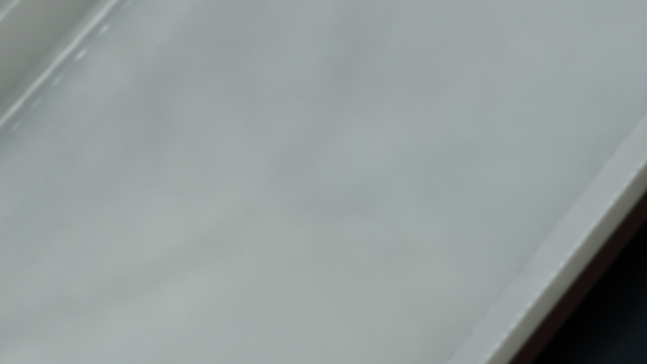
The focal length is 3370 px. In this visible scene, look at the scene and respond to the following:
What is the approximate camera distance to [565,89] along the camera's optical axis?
0.39 metres

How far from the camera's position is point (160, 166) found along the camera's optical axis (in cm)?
43.1

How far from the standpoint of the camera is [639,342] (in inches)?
13.84

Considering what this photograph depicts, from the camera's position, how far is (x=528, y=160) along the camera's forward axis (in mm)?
385

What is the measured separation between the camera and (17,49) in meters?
0.47

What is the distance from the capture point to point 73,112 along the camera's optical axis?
1.505 feet

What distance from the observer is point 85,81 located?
0.46m

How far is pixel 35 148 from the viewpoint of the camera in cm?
45.7

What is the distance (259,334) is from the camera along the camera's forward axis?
1.271ft

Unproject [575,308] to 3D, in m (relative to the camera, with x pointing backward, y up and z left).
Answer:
(-0.363, -0.014, -0.027)

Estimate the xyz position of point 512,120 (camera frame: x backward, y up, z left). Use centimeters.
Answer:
(-39.3, 0.7, -2.2)
